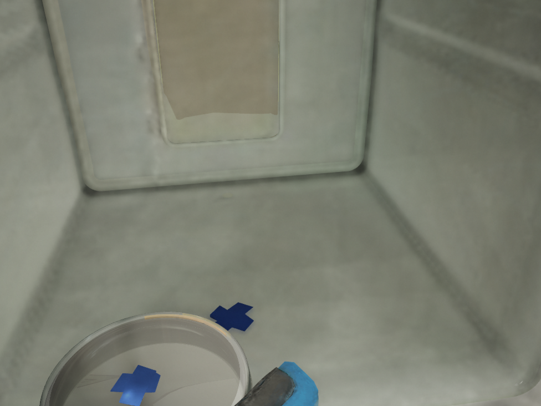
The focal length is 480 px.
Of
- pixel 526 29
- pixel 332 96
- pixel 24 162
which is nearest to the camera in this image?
pixel 526 29

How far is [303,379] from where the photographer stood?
164 mm

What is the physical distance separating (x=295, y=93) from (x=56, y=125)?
197mm

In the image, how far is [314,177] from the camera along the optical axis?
46.2cm

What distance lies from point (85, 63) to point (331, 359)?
0.967 ft

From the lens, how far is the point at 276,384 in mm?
160

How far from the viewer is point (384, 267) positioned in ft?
1.094

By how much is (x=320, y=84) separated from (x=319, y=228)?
13.3 cm

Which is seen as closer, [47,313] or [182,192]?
[47,313]

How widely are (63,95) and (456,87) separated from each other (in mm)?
297

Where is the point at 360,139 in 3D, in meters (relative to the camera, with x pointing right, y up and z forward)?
(0.084, 0.060, 0.455)

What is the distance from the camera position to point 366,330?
27.8 cm

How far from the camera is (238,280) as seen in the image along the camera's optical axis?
32.1 cm

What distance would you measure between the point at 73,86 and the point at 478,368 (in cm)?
35.2

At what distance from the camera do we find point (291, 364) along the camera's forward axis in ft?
0.577

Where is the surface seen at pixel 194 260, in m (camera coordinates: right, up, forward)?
(-0.054, -0.041, 0.342)

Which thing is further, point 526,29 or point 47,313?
point 47,313

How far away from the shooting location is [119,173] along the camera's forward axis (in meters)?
0.433

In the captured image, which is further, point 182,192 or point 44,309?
point 182,192

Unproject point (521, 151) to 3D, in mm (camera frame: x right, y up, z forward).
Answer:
(122, 25, 235)

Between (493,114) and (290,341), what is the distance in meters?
0.164

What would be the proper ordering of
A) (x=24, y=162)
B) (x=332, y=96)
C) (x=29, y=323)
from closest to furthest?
(x=29, y=323)
(x=24, y=162)
(x=332, y=96)

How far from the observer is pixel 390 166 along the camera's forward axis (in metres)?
0.404
